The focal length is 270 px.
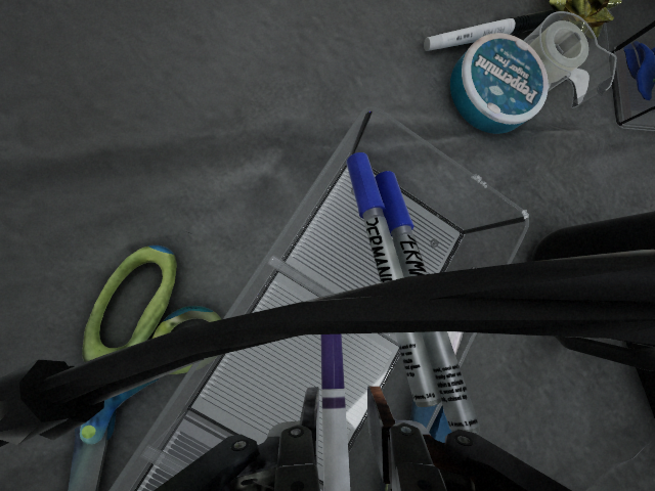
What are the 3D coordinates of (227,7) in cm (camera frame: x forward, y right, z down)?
(21.4, -7.8, -18.6)

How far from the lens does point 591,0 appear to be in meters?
0.24

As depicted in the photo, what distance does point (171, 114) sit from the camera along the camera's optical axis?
20.0cm

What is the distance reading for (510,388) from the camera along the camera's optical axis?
0.716 feet

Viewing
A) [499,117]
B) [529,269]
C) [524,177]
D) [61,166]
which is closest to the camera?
[529,269]

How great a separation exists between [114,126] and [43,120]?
0.142ft

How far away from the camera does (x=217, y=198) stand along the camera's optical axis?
0.20 metres

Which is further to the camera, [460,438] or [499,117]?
[499,117]

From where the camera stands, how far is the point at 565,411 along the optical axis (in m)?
0.23

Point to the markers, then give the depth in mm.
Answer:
(461, 400), 138 mm

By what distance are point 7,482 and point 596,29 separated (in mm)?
564

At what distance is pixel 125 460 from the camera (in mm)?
174

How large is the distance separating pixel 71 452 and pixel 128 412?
0.04 m

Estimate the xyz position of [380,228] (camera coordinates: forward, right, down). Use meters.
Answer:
(0.176, 0.034, -0.011)

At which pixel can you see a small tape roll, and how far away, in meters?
(578, 46), 0.238 meters

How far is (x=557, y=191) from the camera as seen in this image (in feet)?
0.80

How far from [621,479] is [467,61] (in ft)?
1.20

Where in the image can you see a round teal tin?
(488,91)

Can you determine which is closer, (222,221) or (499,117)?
(222,221)

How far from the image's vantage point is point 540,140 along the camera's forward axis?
9.36 inches

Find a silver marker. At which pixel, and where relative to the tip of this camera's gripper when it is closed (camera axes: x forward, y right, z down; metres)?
[430,394], offset (-0.001, 0.045, -0.007)
